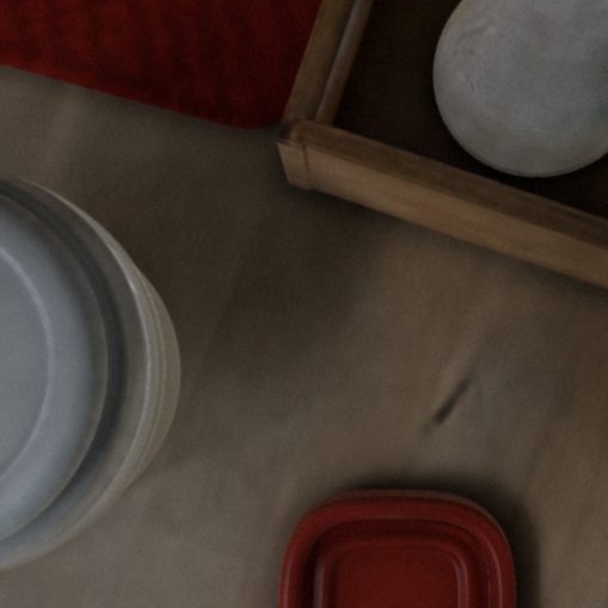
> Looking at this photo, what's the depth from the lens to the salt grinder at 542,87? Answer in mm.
219 millimeters.
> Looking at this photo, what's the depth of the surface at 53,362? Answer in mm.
205 millimeters.
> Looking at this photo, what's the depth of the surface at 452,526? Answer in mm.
273 millimeters.
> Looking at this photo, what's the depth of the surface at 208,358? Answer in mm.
287 millimeters.
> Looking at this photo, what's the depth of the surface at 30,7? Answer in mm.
295 millimeters.
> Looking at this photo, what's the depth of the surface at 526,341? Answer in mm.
282 millimeters.
